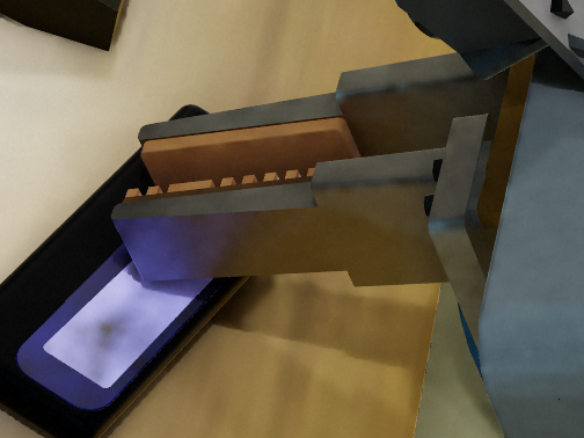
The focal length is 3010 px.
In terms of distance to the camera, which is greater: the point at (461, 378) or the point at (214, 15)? The point at (461, 378) is further away.
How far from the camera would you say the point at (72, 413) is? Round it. 0.51 m, roughly.
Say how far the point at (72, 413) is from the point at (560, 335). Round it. Close to 0.10 m.
